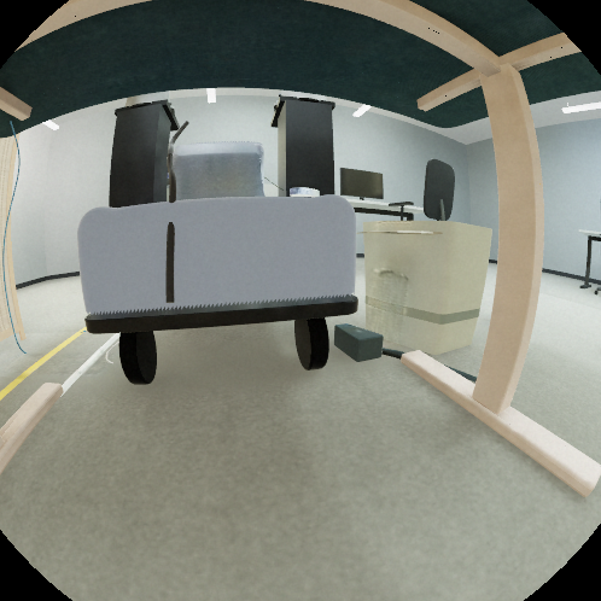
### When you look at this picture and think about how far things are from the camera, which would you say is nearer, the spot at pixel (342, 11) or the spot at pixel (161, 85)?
the spot at pixel (342, 11)

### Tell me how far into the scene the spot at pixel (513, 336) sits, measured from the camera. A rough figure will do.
14 inches

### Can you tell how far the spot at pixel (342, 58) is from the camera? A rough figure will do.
14 inches

